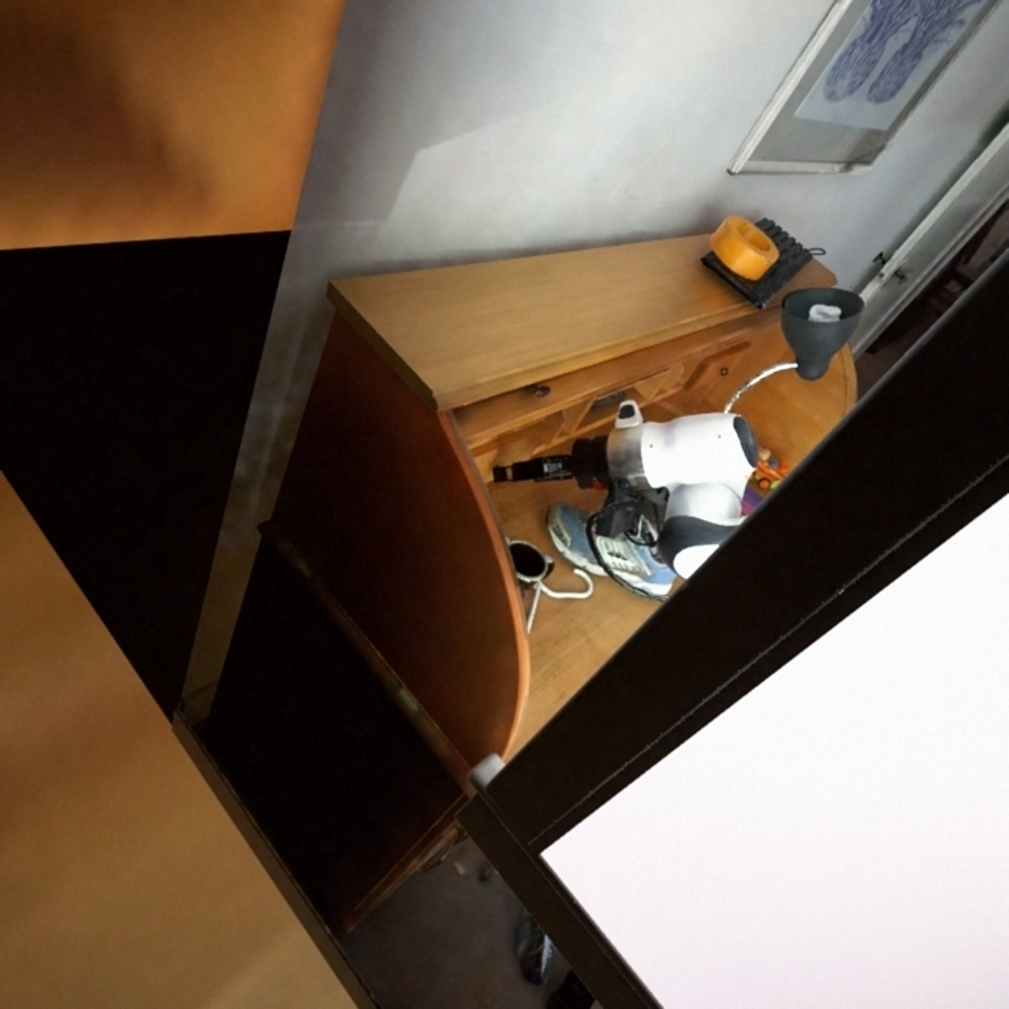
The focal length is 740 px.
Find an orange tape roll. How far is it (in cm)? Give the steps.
Location: (746, 262)
Edge pixels: (720, 227), (768, 269)
Size in the image = √((768 - 720)² + (269 - 227)²) = 64 px
Real size ≈ 11.5 cm
Depth = focal length · real size / size in the image = 740 · 11.5 / 64 = 133.0 cm
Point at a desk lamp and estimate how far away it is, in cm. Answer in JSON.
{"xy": [824, 327], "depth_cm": 119.5}
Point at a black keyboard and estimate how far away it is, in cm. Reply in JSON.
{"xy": [769, 287], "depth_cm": 136.6}
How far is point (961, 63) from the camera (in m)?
1.923
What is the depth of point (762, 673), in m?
0.580
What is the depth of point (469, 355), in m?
0.848
